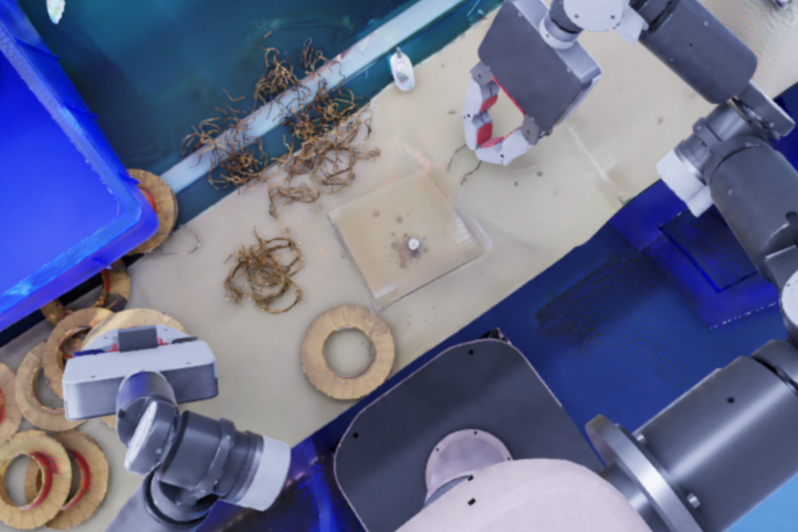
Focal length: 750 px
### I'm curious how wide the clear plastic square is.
~6.7 inches

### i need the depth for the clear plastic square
~44.5 inches

